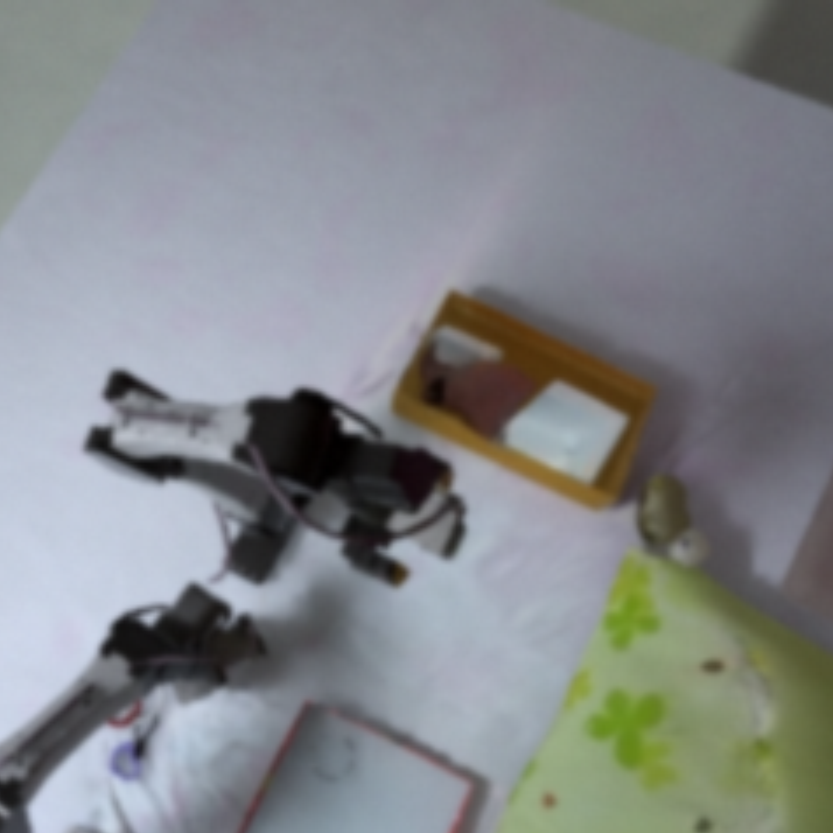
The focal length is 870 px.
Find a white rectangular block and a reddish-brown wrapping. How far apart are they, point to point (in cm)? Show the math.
White rectangular block: at (565, 439), depth ~ 129.9 cm
Reddish-brown wrapping: at (488, 383), depth ~ 131.3 cm
Offset in the image plane ~ 14.2 cm
Depth offset = 131.3 - 129.9 = 1.4 cm
Total distance = sqrt(offset in the image plane**2 + depth offset**2) = sqrt(14.2**2 + 1.4**2) = 14.3 cm
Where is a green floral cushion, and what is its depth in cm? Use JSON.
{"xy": [673, 824], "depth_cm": 106.7}
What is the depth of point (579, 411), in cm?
130.9
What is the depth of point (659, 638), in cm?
117.9
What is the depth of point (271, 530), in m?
1.211
